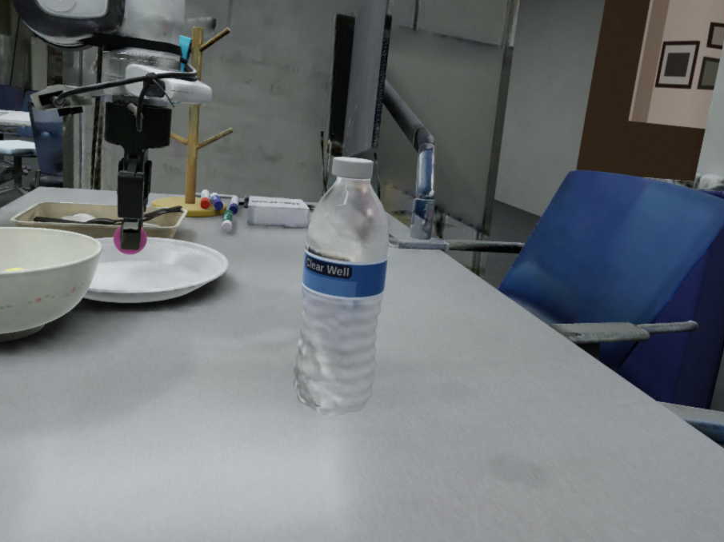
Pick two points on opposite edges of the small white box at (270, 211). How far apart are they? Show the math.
Physical span ≈ 11.1 cm
Endpoints: (248, 210), (308, 214)
Span in the image = √((308 - 248)² + (214 - 210)²) = 60 px
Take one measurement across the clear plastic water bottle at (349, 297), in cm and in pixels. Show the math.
Physical span ≈ 5.9 cm
Endpoints: (302, 293), (382, 300)
Span in the image = √((382 - 302)² + (300 - 293)²) = 80 px
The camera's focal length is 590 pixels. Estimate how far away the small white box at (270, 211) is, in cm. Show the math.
Distance from the camera = focal length × physical span / span in the image = 590 × 11.1 / 60 = 109.2 cm
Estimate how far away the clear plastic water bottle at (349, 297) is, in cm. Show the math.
Distance from the camera = focal length × physical span / span in the image = 590 × 5.9 / 80 = 43.5 cm
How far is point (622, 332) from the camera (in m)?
0.91
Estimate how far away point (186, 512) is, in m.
0.33
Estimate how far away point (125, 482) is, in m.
0.35
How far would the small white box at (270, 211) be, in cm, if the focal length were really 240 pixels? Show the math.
Distance from the camera = focal length × physical span / span in the image = 240 × 11.1 / 60 = 44.4 cm
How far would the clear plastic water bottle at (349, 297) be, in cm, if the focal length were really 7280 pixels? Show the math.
Distance from the camera = focal length × physical span / span in the image = 7280 × 5.9 / 80 = 536.9 cm
